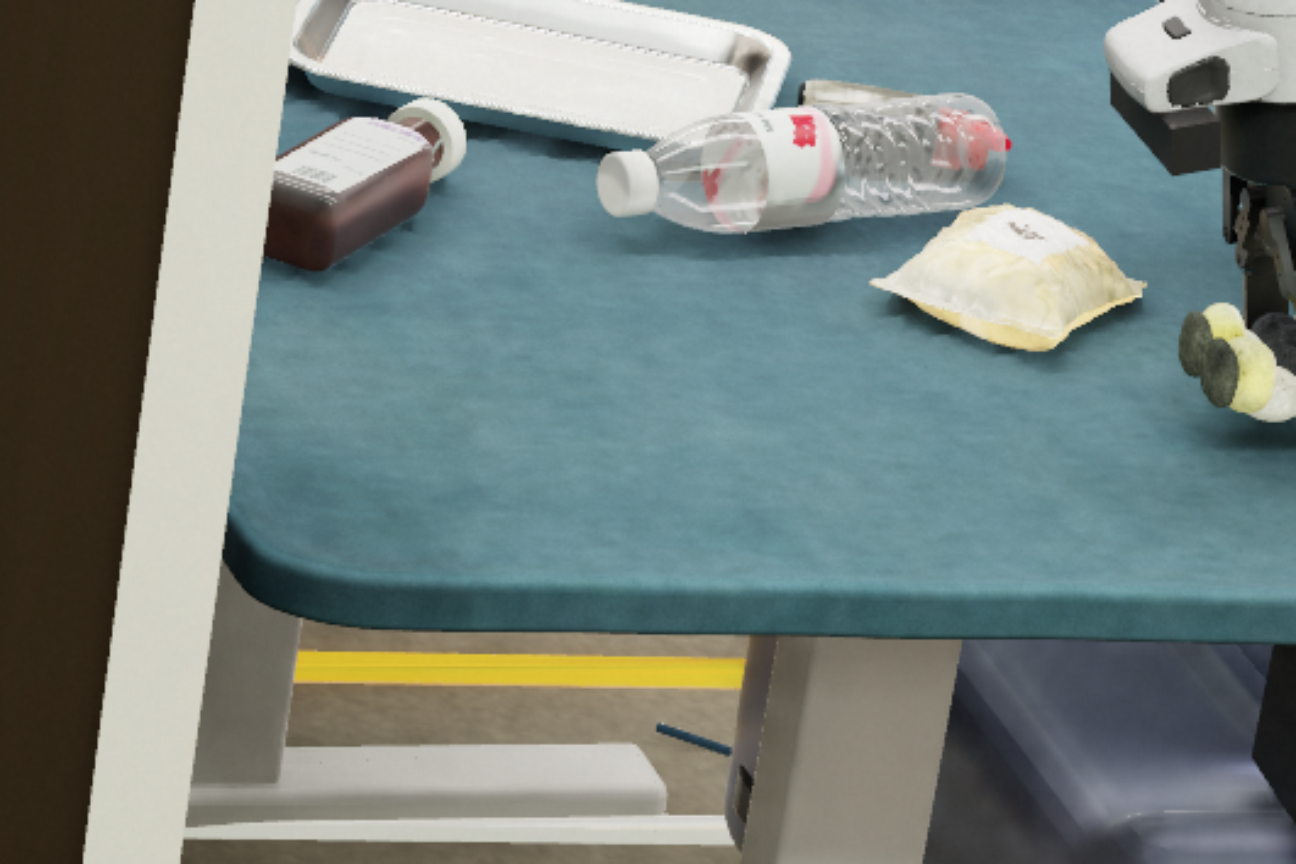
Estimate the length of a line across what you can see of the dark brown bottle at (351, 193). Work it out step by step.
Actual span ≈ 6.2 cm
Edges: (316, 134), (378, 237)
Span in the image = sqrt((378 - 316)^2 + (237 - 134)^2) = 120 px
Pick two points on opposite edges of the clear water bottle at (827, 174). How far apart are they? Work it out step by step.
Actual span ≈ 5.8 cm
Edges: (821, 107), (831, 219)
Span in the image = sqrt((831 - 821)^2 + (219 - 107)^2) = 112 px
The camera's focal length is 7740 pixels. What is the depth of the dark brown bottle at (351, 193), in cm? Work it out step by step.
Depth = focal length * actual span / span in the image = 7740 * 6.2 / 120 = 399.9 cm
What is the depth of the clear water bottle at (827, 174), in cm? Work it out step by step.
Depth = focal length * actual span / span in the image = 7740 * 5.8 / 112 = 400.8 cm
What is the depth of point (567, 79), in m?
4.128
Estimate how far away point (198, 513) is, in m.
3.099
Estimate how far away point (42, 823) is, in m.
3.188
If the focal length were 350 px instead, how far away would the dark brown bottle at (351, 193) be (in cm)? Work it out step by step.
Depth = focal length * actual span / span in the image = 350 * 6.2 / 120 = 18.1 cm
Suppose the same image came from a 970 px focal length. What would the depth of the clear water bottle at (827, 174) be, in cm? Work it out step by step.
Depth = focal length * actual span / span in the image = 970 * 5.8 / 112 = 50.2 cm
